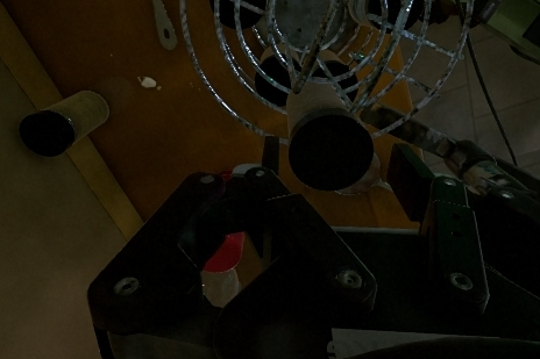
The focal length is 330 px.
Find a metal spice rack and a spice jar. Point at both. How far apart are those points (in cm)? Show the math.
Metal spice rack: at (304, 18), depth ≈ 35.6 cm
Spice jar: at (77, 109), depth ≈ 34.9 cm
Difference across the image ≈ 25.7 cm
Depth difference = 35.6 - 34.9 = 0.7 cm
Straight-line distance = sqrt(difference across the image^2 + depth difference^2) = sqrt(25.7^2 + 0.7^2) = 25.7 cm
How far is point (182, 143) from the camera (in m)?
0.42
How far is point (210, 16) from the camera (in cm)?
36.4
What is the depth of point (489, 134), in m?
1.40
